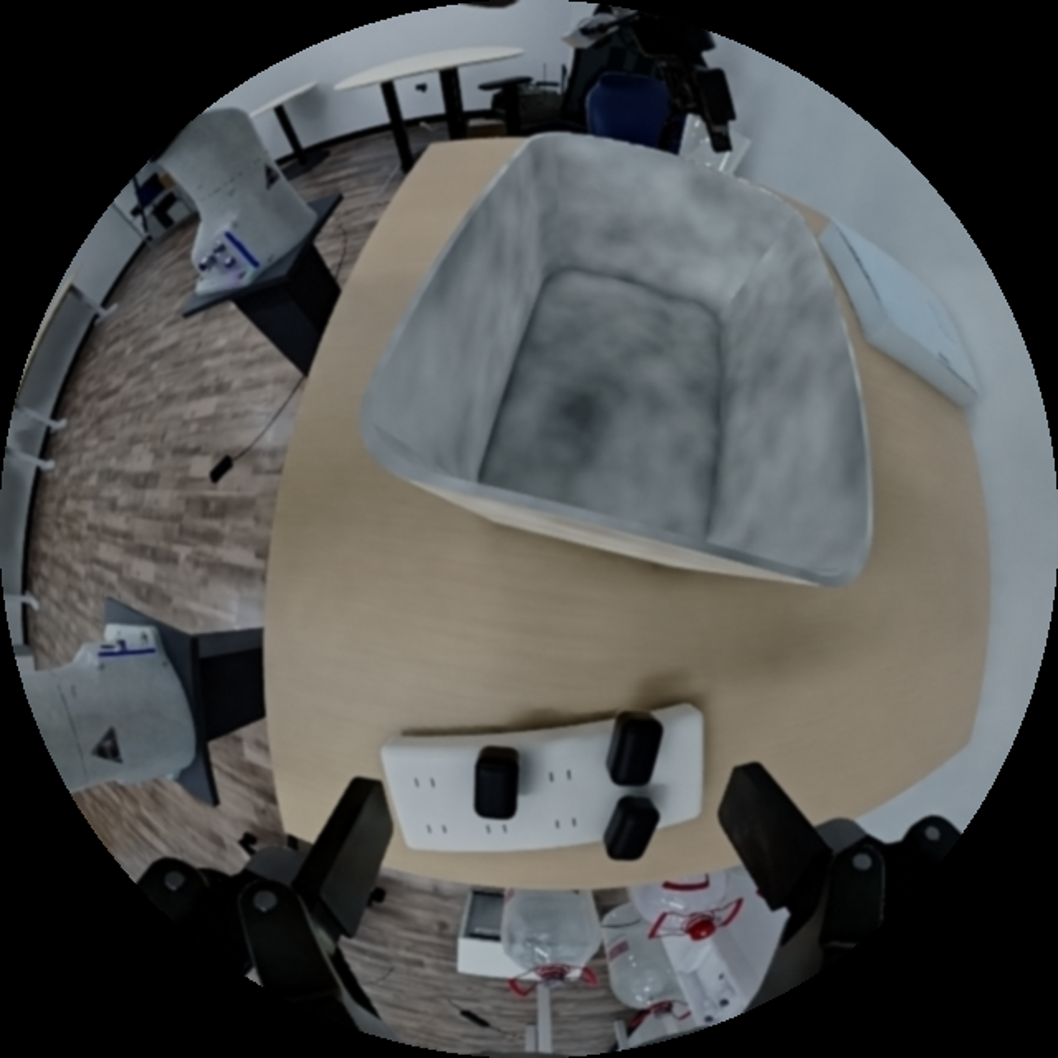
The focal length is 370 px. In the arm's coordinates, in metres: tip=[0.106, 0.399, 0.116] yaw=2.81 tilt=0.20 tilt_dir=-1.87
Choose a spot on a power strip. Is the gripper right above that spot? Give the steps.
Power strip: pixel (622, 781)
Where the gripper would land: (542, 662)
Gap right in the picture ≈ 0.047 m
Gap up in the picture ≈ -0.066 m
Picture right, in the arm's axes = (cos(yaw), sin(yaw)) = (cos(2.81), sin(2.81)) = (-0.946, 0.326)
Picture up, in the arm's axes = (-sin(yaw), cos(yaw)) = (-0.326, -0.946)
Move = gap right · picture right + gap up · picture up = 0.047 · (-0.946, 0.326) + (-0.066) · (-0.326, -0.946) = (-0.023, 0.078) m
New position = tip + move = (0.106, 0.399) + (-0.023, 0.078) = (0.083, 0.477) m
Length of the move = √((-0.023)² + 0.078²) = 0.081 m
Lined up (within 0.02 m)? 0.081 ≥ 0.02, so no
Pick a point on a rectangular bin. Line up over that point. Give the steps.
Rectangular bin: pixel (667, 397)
Where the gripper would land: (542, 662)
Gap right in the picture ≈ 0.105 m
Gap up in the picture ≈ 0.208 m
Picture right, in the arm's axes = (cos(yaw), sin(yaw)) = (cos(2.81), sin(2.81)) = (-0.946, 0.326)
Picture up, in the arm's axes = (-sin(yaw), cos(yaw)) = (-0.326, -0.946)
Move = gap right · picture right + gap up · picture up = 0.105 · (-0.946, 0.326) + 0.208 · (-0.326, -0.946) = (-0.167, -0.163) m
New position = tip + move = (0.106, 0.399) + (-0.167, -0.163) = (-0.061, 0.236) m
Length of the move = √((-0.167)² + (-0.163)²) = 0.233 m
Lined up to begin with (within 0.02 m)? 0.233 ≥ 0.02, so no
